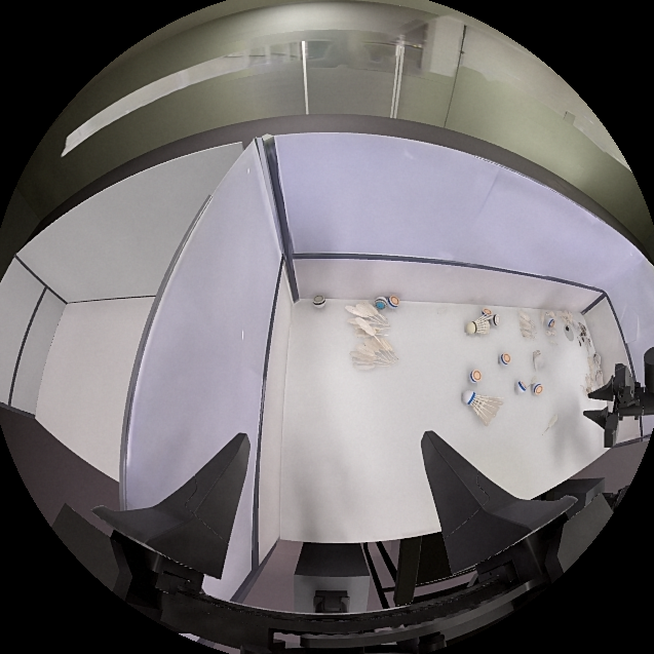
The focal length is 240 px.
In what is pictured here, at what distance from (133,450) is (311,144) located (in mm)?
318

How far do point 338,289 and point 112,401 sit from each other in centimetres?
62.9

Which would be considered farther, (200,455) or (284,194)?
(284,194)

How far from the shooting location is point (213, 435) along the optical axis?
15.8 cm

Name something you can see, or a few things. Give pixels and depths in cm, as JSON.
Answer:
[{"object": "shuttlecock", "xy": [491, 414], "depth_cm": 34.6}]

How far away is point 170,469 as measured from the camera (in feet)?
0.328

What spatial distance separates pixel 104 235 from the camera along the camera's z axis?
318 millimetres

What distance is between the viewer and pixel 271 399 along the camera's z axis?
331mm

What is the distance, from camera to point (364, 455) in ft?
1.215

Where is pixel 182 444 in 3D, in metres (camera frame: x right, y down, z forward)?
(-0.092, 0.074, 0.117)

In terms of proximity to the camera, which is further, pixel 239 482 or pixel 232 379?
pixel 232 379

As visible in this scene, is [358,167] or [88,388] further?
[88,388]

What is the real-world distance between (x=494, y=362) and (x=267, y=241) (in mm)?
524

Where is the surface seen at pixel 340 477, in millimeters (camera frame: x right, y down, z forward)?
(23, 263, 352)

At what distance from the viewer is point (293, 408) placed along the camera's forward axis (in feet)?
1.348

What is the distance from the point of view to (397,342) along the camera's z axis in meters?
0.469

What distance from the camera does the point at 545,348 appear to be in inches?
17.53

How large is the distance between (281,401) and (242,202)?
32.3 cm
